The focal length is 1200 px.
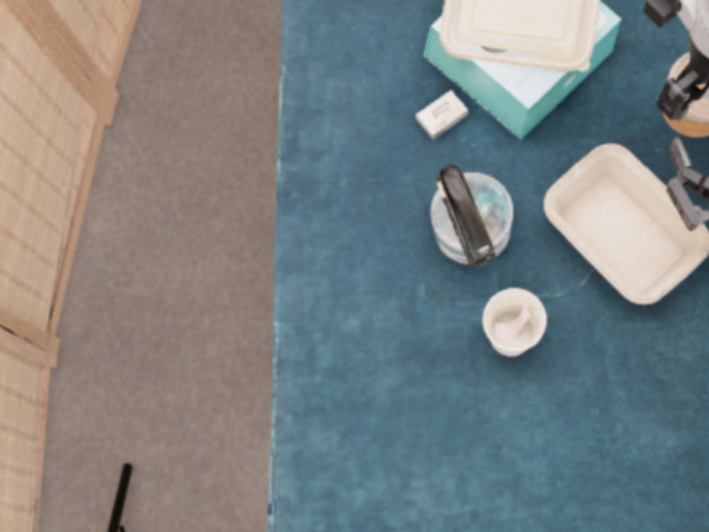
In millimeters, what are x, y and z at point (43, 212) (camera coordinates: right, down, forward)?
(-550, -94, 2126)

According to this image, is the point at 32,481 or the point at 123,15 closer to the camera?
the point at 32,481

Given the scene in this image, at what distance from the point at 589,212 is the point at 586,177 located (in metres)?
0.047

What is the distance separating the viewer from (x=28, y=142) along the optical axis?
2027 millimetres

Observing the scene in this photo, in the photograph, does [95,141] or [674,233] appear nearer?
[674,233]

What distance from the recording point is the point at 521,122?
1.479 metres

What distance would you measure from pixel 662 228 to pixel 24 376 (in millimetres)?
1182

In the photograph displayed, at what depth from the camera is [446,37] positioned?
1.457 metres

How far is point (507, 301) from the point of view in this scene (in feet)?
4.660

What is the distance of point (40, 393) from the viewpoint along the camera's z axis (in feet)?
7.153

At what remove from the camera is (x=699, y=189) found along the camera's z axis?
4.419 feet

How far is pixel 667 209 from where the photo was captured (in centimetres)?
143.6

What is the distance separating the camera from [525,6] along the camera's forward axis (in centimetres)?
145.2

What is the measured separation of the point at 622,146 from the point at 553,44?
148 millimetres

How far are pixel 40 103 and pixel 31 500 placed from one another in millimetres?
698

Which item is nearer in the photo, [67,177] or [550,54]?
[550,54]

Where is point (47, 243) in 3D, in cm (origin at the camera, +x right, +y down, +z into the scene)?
(-55.2, -4.1, 216.3)
